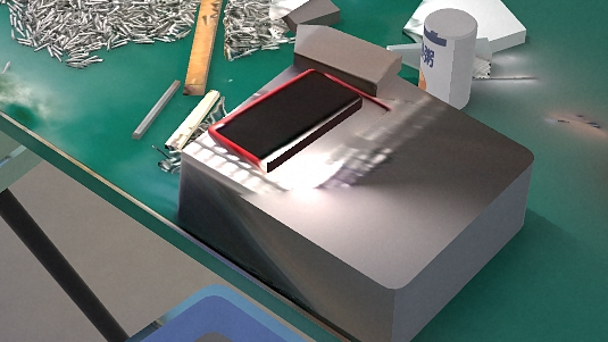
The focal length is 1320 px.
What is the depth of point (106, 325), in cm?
228.7
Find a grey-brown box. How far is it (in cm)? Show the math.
Location: (323, 50)
Endpoints: (295, 41), (394, 77)
Apparent span = √((394 - 295)² + (77 - 41)²) = 105 px
Actual span ≈ 12.8 cm
Distance from the camera = focal length · actual span / apparent span = 1320 · 12.8 / 105 = 160.9 cm
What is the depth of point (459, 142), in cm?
148.0
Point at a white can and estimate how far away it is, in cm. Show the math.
Location: (442, 59)
Endpoints: (421, 55), (473, 61)
Apparent span = √((473 - 421)² + (61 - 55)²) = 52 px
Actual span ≈ 6.4 cm
Distance from the camera = focal length · actual span / apparent span = 1320 · 6.4 / 52 = 162.5 cm
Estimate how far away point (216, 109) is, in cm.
168.6
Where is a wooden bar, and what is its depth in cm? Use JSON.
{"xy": [203, 42], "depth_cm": 177.3}
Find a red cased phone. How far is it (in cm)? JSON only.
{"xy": [249, 138], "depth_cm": 147.0}
